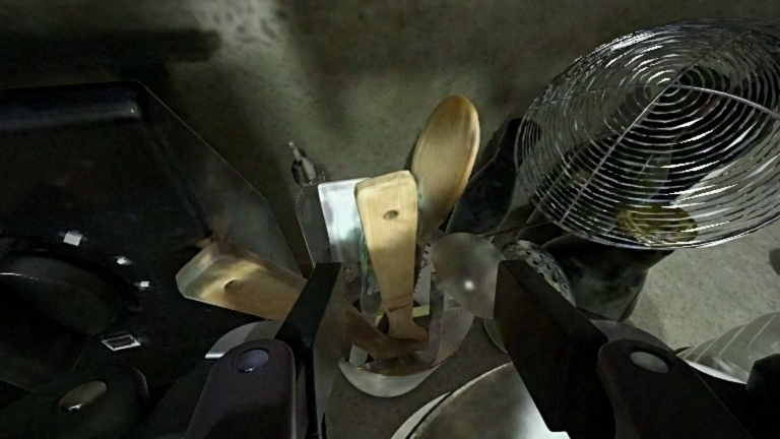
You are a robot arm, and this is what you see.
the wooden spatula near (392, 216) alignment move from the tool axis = left by 0.8cm, then up by 0.8cm
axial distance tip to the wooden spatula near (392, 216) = 5.6cm
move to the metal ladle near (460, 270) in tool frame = right by 3.0cm, then down by 2.7cm, then forward by 7.4cm
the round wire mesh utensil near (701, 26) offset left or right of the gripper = right by 15.4cm
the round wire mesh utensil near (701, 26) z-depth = 16.6cm
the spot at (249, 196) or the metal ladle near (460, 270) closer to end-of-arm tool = the metal ladle near (460, 270)
